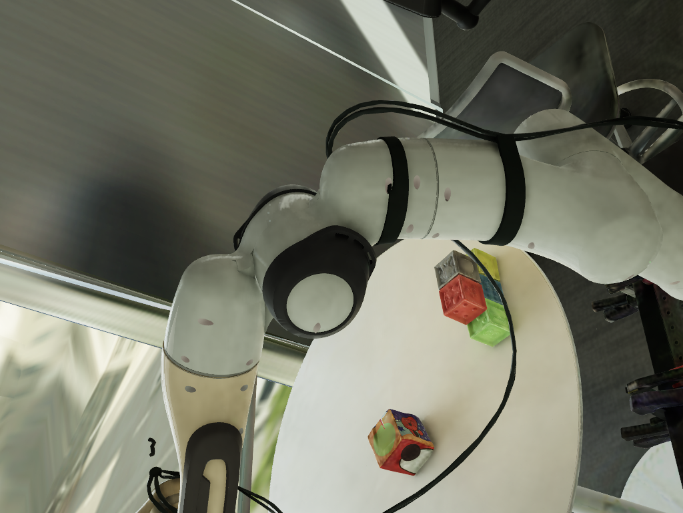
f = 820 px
How far into the scene is pixel (517,105), counting from the camera? (in m) Format: JSON
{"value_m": 2.0}
How far into the scene is the red block located at (461,290), counting from the camera? (in m) Format: JSON
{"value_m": 1.4}
How far into the scene is pixel (523,272), counting from the camera? (in m) Format: JSON
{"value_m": 1.4}
